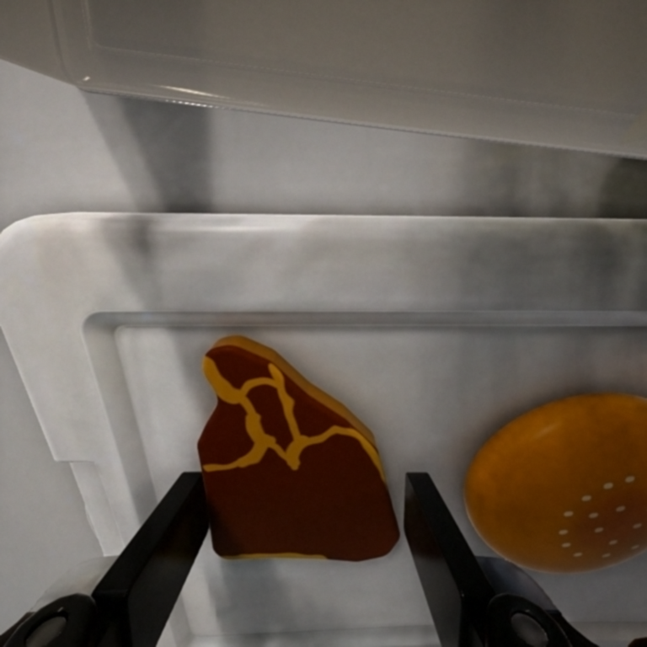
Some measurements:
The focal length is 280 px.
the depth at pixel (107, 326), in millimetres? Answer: Around 73 mm
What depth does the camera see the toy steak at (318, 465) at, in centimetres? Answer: Around 8.1 cm
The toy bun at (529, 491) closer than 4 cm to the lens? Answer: No
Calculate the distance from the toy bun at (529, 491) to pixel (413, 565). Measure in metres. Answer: Around 0.064 m
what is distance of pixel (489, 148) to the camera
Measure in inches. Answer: Around 2.8 in
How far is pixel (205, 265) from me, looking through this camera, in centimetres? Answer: Around 6.6 cm
